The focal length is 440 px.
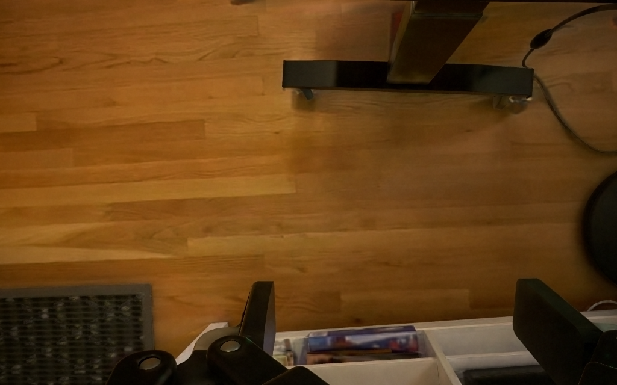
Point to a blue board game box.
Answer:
(379, 329)

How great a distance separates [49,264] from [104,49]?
67.2 cm

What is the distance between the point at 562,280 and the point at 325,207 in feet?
2.21

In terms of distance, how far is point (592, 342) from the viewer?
0.375 ft

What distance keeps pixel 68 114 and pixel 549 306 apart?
1.45 m

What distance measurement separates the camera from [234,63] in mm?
1265

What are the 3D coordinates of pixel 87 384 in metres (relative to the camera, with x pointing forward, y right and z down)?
(1.318, -0.669, 0.582)

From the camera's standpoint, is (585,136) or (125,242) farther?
(125,242)

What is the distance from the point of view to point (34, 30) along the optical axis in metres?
1.32

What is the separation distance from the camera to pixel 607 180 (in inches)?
45.30

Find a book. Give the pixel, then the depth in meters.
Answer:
(320, 358), 1.025 meters

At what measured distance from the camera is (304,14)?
1.24 m

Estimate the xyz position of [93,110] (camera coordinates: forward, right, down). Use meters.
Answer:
(1.308, -0.646, -0.245)

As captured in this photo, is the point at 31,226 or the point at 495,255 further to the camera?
the point at 31,226

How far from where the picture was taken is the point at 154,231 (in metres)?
1.29

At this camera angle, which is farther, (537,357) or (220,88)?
(220,88)

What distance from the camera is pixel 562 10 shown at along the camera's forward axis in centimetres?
117.8

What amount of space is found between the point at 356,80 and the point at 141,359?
1.05 m

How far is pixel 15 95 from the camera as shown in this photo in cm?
133.2
